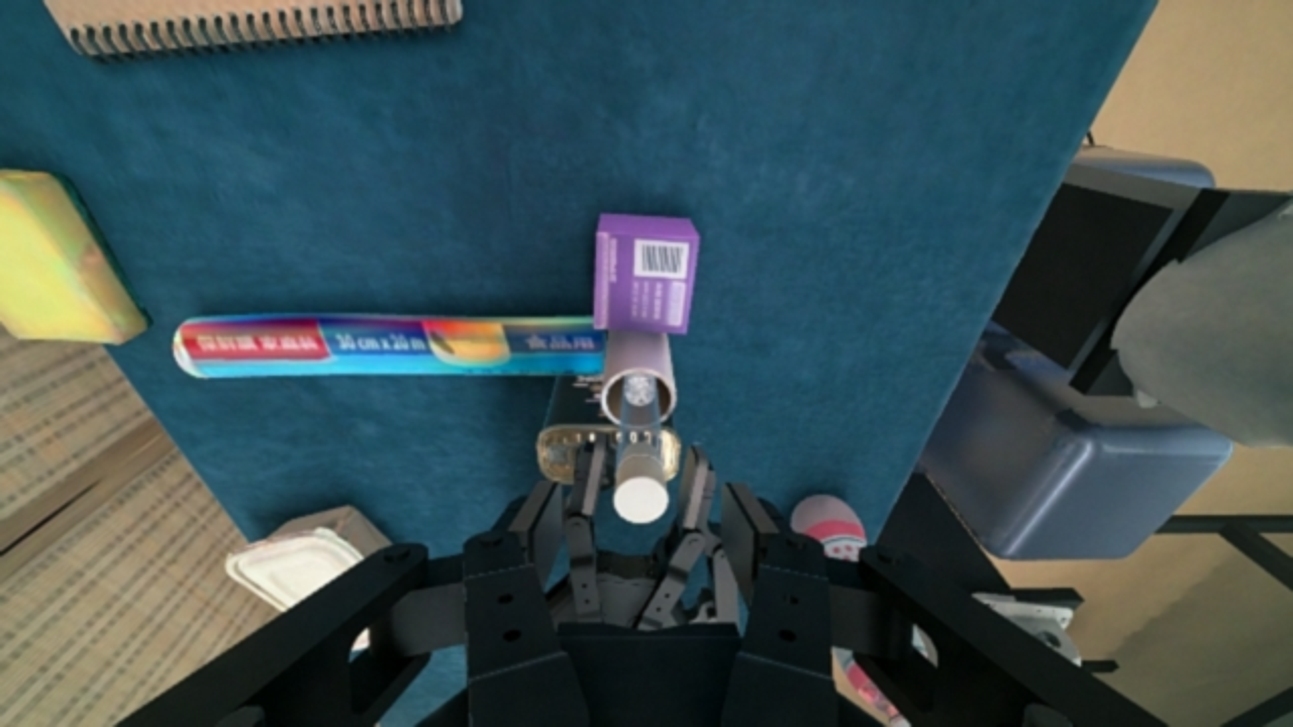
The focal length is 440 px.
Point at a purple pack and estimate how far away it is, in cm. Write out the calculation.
Position in the image: (649, 247)
Edges: (642, 331), (649, 216)
Apparent size = sqrt((649 - 642)^2 + (331 - 216)^2) = 115 px
Physical size ≈ 7.7 cm
Depth = focal length * physical size / apparent size = 440 * 7.7 / 115 = 29.5 cm
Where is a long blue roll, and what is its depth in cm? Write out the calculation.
Position in the image: (366, 336)
Edges: (389, 315), (390, 373)
Apparent size = sqrt((390 - 389)^2 + (373 - 315)^2) = 58 px
Physical size ≈ 4.2 cm
Depth = focal length * physical size / apparent size = 440 * 4.2 / 58 = 31.9 cm
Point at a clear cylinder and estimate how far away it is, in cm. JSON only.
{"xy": [633, 443], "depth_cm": 18.5}
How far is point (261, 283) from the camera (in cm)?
32.4
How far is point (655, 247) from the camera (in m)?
0.273
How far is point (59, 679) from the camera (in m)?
0.598
